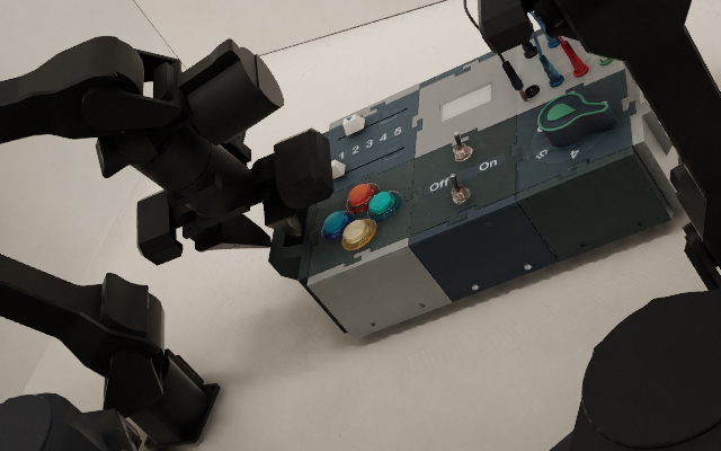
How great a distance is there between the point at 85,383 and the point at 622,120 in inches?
25.19

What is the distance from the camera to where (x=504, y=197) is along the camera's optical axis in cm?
117.3

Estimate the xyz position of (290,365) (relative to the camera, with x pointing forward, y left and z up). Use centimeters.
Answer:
(132.5, 6.3, -12.6)

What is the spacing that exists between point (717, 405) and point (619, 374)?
71 millimetres

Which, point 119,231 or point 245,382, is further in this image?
point 119,231

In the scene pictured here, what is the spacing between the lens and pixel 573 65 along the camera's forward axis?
1.23 m

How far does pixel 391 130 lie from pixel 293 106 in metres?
0.34

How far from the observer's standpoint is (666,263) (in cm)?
114.9

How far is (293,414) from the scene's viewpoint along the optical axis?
127.5 centimetres

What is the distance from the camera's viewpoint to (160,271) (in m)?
1.57

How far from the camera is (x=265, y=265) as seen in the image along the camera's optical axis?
57.54 inches

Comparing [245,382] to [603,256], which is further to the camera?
[245,382]

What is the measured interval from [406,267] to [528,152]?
13.8 cm

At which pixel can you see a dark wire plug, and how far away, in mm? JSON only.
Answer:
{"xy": [510, 72], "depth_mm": 1223}

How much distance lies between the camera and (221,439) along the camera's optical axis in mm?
1307

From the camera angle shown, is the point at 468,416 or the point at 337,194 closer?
the point at 468,416

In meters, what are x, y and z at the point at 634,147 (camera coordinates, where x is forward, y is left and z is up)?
(1.129, -0.211, 0.060)

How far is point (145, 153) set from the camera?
115.1 cm
